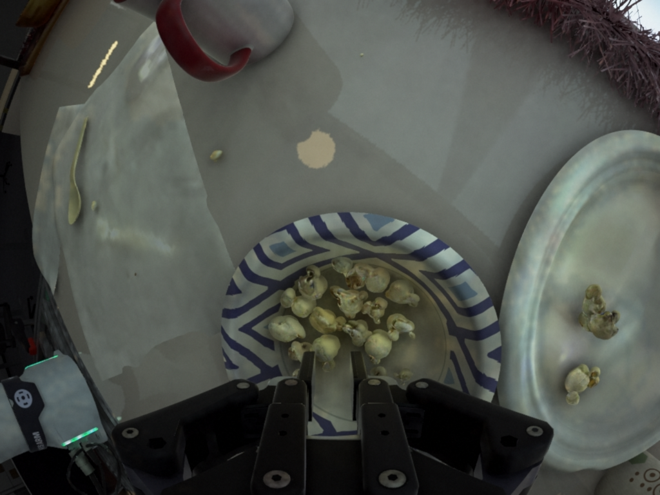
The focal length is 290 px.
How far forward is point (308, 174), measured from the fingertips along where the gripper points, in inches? about 1.0 in
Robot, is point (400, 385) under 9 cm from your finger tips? yes
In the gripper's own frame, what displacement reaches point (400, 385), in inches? right by 1.6 in; down by 0.6 in; forward by 0.3 in
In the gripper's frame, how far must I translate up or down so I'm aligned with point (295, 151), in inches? up by 4.9 in
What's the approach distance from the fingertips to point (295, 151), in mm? about 28 mm
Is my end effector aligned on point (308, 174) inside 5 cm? no
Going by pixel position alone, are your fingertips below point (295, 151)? yes
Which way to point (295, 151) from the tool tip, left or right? left
